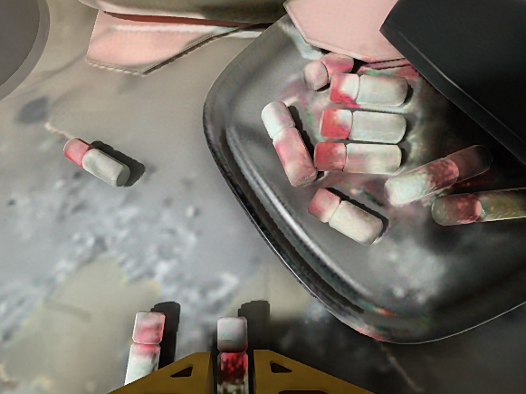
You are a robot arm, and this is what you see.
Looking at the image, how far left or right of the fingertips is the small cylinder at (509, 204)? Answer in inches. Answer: 2.8 inches right
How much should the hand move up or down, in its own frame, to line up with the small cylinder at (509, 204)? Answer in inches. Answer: 1.6 inches up
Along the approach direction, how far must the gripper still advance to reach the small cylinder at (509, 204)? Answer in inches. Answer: 0.5 inches
